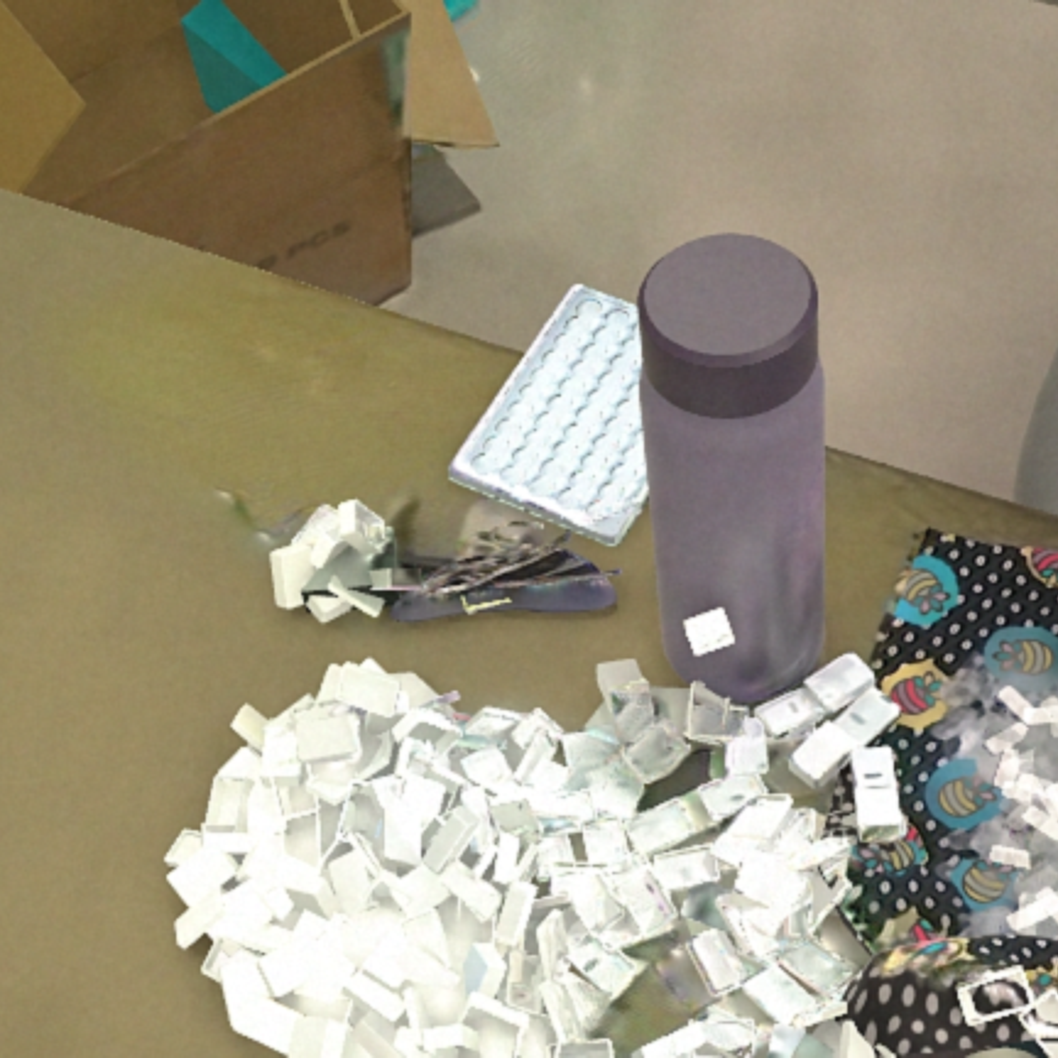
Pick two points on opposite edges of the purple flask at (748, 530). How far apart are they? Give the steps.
Physical size ≈ 7.2 cm
Opposite edges: (651, 536), (824, 526)
Size in pixels = √((824 − 651)² + (536 − 526)²) = 173 px
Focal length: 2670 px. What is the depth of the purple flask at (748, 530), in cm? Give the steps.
Distance = focal length × physical size / size in pixels = 2670 × 7.2 / 173 = 111.1 cm
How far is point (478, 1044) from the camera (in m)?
1.110
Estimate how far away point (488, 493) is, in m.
1.277
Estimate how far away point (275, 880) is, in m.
1.159
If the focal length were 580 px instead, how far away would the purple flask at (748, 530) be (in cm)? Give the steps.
Distance = focal length × physical size / size in pixels = 580 × 7.2 / 173 = 24.1 cm
